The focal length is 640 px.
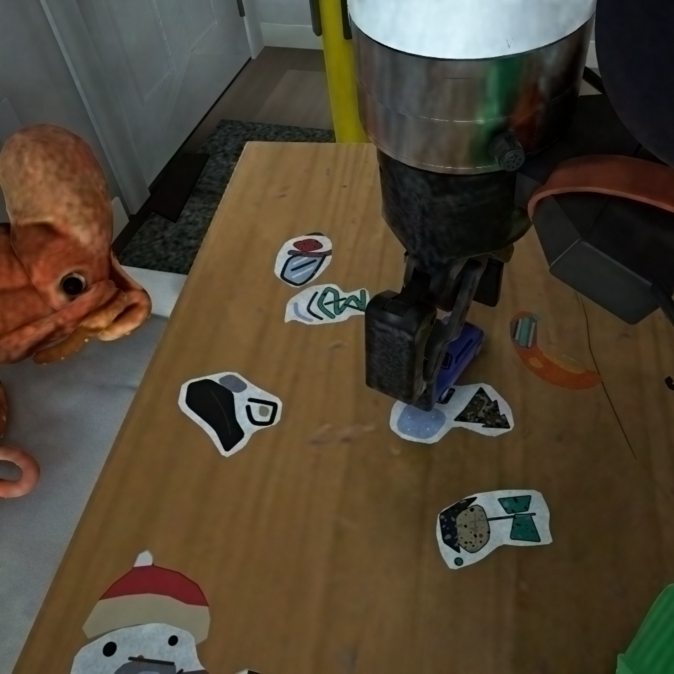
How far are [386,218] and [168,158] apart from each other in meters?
2.027

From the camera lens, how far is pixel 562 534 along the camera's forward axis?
1.105ft

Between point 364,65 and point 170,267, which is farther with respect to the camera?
point 170,267

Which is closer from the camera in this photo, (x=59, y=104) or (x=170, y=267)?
(x=59, y=104)

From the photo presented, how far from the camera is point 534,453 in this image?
0.368m

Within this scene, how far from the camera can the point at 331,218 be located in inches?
20.50

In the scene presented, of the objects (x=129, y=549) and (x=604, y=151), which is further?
(x=129, y=549)

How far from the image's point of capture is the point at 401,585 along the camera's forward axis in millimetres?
328

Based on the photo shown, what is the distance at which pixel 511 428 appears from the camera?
14.95 inches

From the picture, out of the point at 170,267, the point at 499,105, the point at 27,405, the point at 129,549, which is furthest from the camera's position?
the point at 170,267

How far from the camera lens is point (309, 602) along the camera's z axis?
12.86 inches

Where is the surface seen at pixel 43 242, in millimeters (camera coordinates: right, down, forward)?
(-462, -149, 1013)

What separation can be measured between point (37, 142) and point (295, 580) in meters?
0.923

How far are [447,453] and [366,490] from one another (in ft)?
0.171

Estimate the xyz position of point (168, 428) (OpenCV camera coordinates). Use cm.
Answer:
(-10.6, 5.7, 40.3)

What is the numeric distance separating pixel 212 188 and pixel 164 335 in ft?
5.590

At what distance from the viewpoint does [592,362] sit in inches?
15.93

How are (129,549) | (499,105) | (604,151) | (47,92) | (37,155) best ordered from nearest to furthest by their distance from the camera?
(499,105) < (604,151) < (129,549) < (37,155) < (47,92)

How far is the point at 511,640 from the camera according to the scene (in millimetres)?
306

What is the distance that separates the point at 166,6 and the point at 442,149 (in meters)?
2.090

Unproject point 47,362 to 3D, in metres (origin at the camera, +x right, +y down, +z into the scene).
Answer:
(-0.468, 0.041, 1.040)

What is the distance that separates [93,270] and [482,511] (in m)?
0.886

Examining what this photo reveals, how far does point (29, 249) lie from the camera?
3.324 feet
